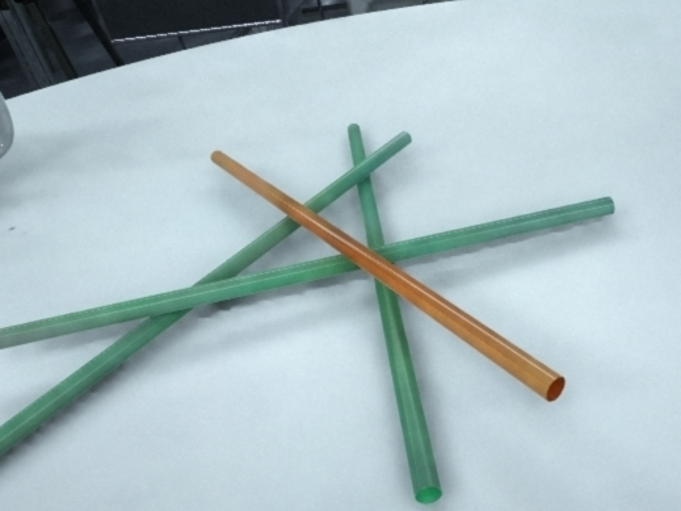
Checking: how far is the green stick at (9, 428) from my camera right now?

212mm

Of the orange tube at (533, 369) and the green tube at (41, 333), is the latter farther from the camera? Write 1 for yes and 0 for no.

1

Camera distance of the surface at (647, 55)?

378mm

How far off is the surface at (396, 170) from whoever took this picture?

318mm

